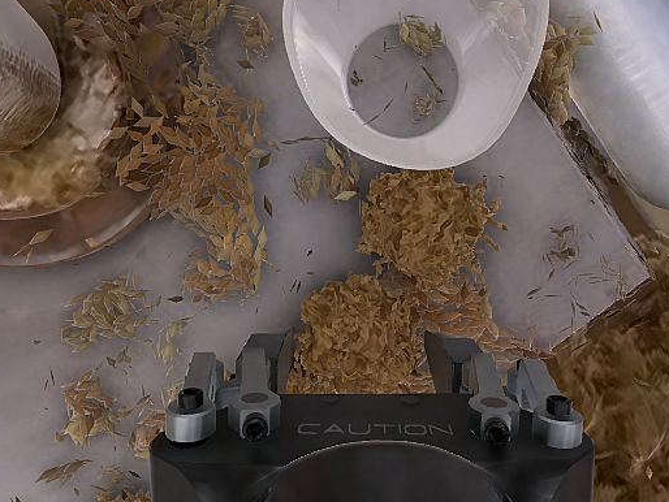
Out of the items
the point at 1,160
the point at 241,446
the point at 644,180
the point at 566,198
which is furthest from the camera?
the point at 644,180

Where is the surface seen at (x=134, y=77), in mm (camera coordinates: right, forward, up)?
(-76, 219, 67)

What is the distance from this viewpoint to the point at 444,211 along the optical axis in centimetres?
21.3

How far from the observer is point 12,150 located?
207 millimetres

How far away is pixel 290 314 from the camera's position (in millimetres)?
244

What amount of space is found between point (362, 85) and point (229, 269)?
3.74 inches

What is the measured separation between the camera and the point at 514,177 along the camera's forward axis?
9.29 inches

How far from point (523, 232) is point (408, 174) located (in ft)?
0.195

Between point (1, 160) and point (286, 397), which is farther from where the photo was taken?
point (1, 160)

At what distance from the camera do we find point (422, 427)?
125mm

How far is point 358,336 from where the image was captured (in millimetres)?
219

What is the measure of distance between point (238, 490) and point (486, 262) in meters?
0.164

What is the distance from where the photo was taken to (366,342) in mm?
219

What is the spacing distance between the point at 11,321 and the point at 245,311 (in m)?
0.098

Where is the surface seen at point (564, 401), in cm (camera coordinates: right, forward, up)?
(4.8, 11.7, -3.1)

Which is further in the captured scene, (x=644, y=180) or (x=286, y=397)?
(x=644, y=180)

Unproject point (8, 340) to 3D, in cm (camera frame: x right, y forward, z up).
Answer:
(-13.7, 24.7, -3.7)

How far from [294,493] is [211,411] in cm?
3.8

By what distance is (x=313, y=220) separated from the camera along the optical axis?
0.239 m

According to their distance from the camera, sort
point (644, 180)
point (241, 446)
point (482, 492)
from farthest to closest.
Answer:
1. point (644, 180)
2. point (241, 446)
3. point (482, 492)

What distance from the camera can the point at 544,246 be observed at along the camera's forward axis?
24.0cm

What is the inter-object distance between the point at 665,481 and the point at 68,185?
0.257 metres

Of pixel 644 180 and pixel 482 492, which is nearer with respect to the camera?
pixel 482 492
